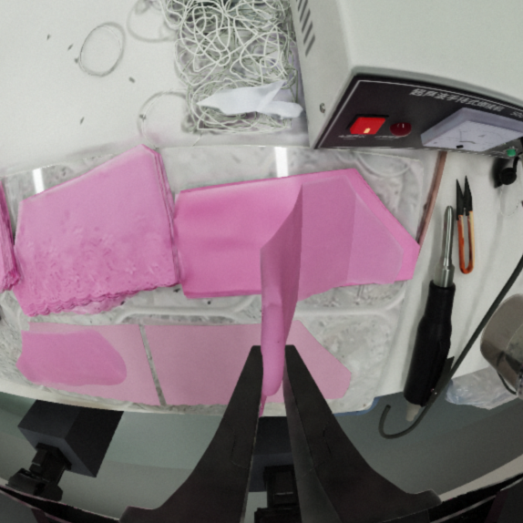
What's the remaining forward stroke to the black cable at x=381, y=425? A rough figure will do. Answer: 4cm
how far sideways is the black cable at x=381, y=425 from the tool tip
A rough figure will do. Answer: 18cm to the right
